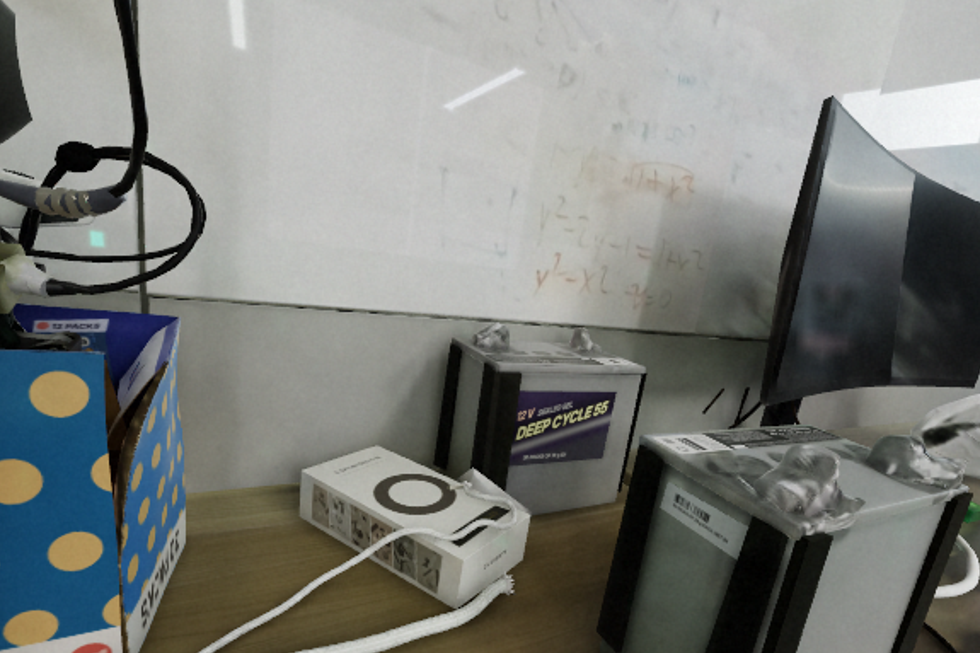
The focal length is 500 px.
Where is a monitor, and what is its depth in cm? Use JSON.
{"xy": [883, 266], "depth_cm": 80.9}
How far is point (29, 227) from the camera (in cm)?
32.8
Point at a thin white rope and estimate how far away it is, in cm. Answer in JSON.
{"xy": [486, 496], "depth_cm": 55.2}
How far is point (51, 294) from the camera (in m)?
0.28
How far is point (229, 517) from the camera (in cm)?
55.3
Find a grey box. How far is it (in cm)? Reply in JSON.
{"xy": [805, 572], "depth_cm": 29.0}
